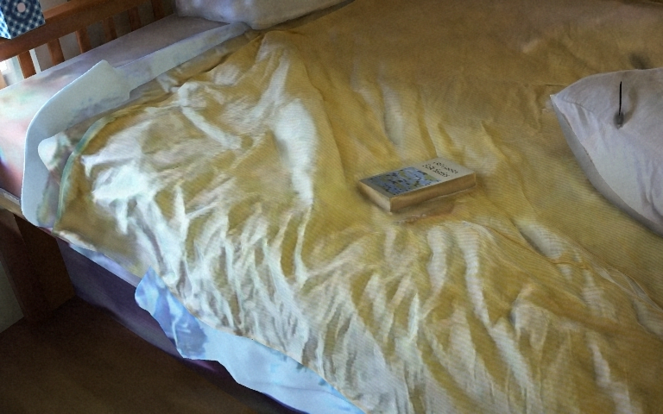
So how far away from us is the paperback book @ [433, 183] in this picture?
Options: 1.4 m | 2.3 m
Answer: 1.4 m
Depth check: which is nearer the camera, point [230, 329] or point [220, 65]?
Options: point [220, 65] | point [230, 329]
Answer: point [230, 329]
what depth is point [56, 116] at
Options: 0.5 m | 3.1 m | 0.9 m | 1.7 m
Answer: 1.7 m
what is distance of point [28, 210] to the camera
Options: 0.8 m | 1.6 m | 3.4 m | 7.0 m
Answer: 1.6 m
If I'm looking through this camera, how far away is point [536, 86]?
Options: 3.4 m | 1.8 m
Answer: 1.8 m
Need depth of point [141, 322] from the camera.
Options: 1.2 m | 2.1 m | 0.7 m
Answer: 2.1 m
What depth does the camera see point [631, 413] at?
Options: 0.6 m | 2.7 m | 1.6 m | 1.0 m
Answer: 1.0 m
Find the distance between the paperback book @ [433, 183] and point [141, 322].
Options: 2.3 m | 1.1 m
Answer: 1.1 m
